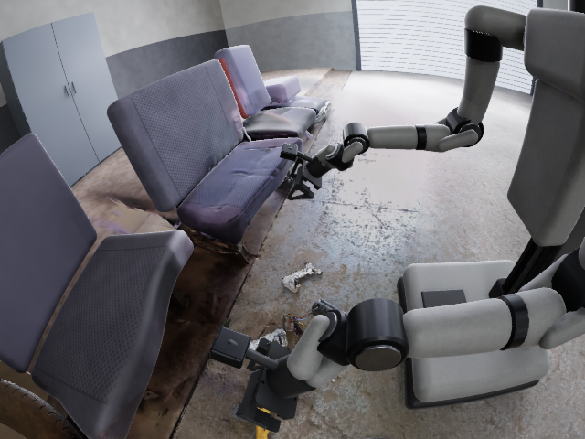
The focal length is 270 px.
closer to camera (the purple-grey car seat at <204, 137> vs the car bench seat at <96, 370>): car bench seat
closer to camera (the point at <21, 243> vs the point at <353, 364>): point at <353, 364>
closer to camera (the point at <383, 173> vs the point at <533, 40>): point at <533, 40>
